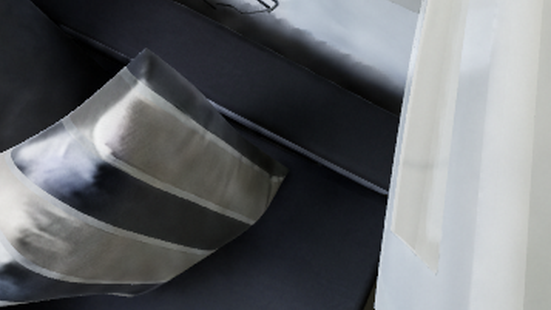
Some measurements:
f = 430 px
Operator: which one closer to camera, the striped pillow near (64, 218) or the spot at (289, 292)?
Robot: the striped pillow near (64, 218)
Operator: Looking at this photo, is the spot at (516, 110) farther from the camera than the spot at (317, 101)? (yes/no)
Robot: no
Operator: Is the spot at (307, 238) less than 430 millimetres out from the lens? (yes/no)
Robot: no
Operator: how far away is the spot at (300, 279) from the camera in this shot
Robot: 880 millimetres
